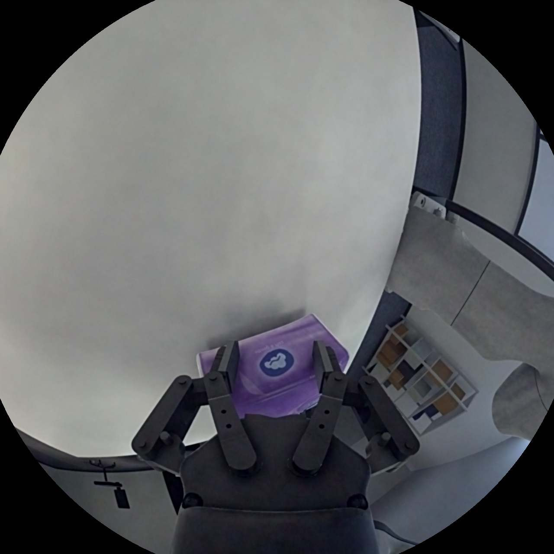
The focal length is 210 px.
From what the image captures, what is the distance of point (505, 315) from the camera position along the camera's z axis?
0.406 feet

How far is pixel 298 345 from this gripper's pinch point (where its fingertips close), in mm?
23

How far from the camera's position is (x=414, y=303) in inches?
10.90

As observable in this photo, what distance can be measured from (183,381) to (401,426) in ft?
0.399

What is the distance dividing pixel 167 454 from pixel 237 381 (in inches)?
3.09

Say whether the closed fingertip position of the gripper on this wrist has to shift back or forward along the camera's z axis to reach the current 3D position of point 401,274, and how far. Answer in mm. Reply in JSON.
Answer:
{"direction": "forward", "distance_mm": 98}

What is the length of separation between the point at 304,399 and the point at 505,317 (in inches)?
9.29

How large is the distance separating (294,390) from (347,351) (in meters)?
0.056

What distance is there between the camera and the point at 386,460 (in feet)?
0.198

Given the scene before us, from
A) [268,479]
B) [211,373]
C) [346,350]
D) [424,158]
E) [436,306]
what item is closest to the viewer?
[268,479]

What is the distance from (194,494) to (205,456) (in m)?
0.020

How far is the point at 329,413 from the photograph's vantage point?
82mm

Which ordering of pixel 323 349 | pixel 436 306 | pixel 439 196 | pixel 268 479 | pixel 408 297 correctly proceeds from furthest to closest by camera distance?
pixel 439 196, pixel 408 297, pixel 436 306, pixel 323 349, pixel 268 479

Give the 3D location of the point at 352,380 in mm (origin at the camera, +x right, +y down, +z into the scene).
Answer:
(48, 65, 114)

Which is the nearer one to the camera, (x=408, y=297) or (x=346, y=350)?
(x=346, y=350)

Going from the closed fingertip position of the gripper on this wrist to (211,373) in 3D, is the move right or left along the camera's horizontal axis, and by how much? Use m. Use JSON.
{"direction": "left", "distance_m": 0.038}

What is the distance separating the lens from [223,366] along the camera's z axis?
0.122 m

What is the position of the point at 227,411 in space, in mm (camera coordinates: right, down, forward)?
(-23, 64, 83)

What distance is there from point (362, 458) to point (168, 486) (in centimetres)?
201.1

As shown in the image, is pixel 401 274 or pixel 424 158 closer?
pixel 401 274

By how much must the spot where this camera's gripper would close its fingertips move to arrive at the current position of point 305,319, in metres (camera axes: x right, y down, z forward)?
(0.028, -0.017, 0.042)

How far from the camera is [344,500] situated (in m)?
0.043

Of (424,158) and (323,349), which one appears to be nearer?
(323,349)

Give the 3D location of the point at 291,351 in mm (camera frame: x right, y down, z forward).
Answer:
(11, 61, 162)

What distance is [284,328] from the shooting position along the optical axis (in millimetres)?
186

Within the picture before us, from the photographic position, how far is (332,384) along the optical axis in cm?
10.6

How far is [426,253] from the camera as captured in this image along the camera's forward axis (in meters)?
0.216
